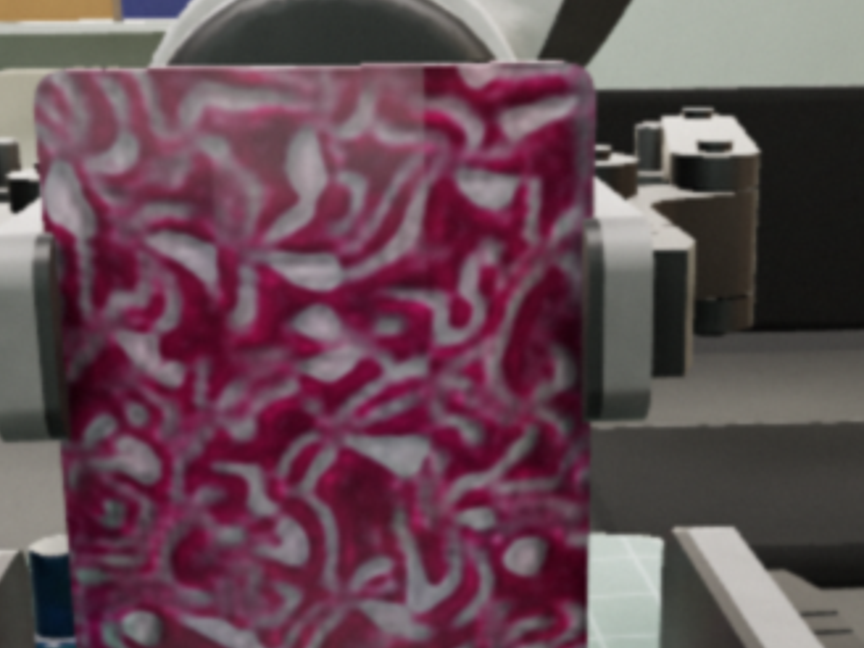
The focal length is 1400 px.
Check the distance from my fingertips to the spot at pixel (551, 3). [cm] 24.4
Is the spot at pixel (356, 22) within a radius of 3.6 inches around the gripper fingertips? no
